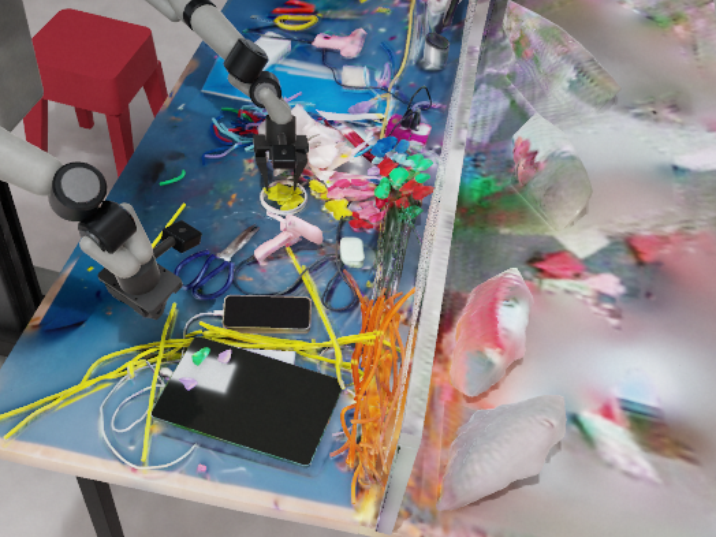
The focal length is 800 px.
How far does the black tablet at <241, 399> lie from the point of view of this shot? (Unit: feet)
Answer:
4.1 ft
does the pink glue gun at <350, 44> sit closer to the lens than pixel <69, 137> does
True or false?
Answer:
True
Measure how far pixel <8, 30> and the black tablet at <241, 399> are from each other. (Unit: feet)
Answer:
2.5 ft
please estimate depth for pixel <261, 45>
(Unit: feet)
Answer:
6.1 ft
What depth does the camera see pixel <25, 74> at? (Unit: feet)
Answer:
4.9 ft
Depth to pixel <317, 231>, please. (Unit: feet)
Answer:
4.8 ft
Tell me the distance from the viewpoint to pixel <8, 30>. (Unit: feet)
Answer:
4.6 ft
Pixel <109, 63> vs pixel <383, 189>, which is nearer the lens?
Answer:
Pixel <383, 189>
